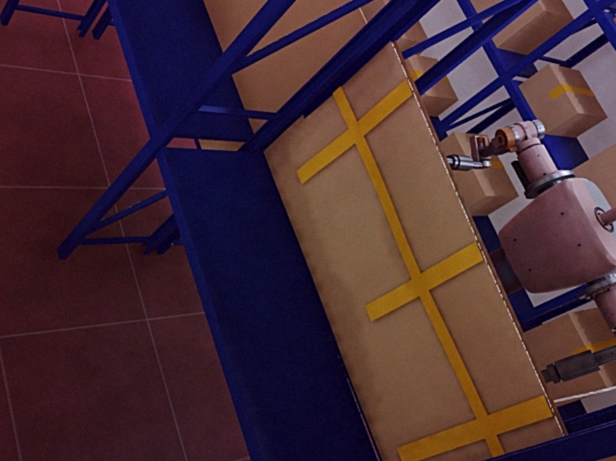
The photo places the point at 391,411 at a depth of 2.11 m.
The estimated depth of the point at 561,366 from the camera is 2.30 m.
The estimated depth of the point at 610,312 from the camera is 2.32 m.
